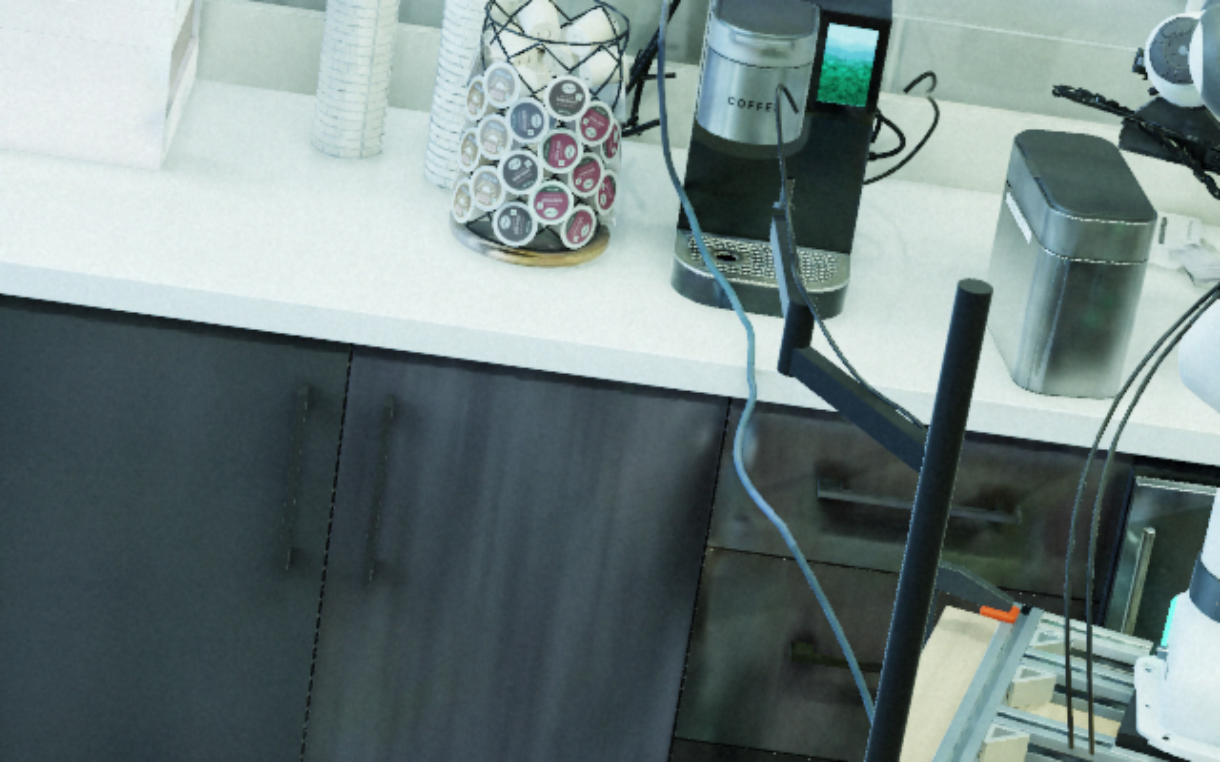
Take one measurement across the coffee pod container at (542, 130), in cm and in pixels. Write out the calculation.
Actual size ≈ 18.0 cm
Endpoints: (461, 121), (621, 140)
Size in pixels = √((621 - 461)² + (140 - 121)²) = 161 px
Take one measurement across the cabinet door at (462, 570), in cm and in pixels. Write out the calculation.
Actual size ≈ 41.3 cm
Endpoints: (328, 552), (693, 603)
Size in pixels = √((693 - 328)² + (603 - 552)²) = 369 px
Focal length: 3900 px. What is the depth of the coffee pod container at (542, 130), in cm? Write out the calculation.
Distance from the camera = focal length · actual size / size in pixels = 3900 · 18.0 / 161 = 436.0 cm
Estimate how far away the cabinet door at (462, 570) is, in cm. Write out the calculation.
Distance from the camera = focal length · actual size / size in pixels = 3900 · 41.3 / 369 = 436.5 cm
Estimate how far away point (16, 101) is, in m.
4.45
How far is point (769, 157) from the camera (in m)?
4.40
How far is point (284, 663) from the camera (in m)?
4.43
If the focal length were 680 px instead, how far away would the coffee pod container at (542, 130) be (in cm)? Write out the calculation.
Distance from the camera = focal length · actual size / size in pixels = 680 · 18.0 / 161 = 76.0 cm
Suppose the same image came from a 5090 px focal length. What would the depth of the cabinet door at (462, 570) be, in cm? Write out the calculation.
Distance from the camera = focal length · actual size / size in pixels = 5090 · 41.3 / 369 = 569.7 cm
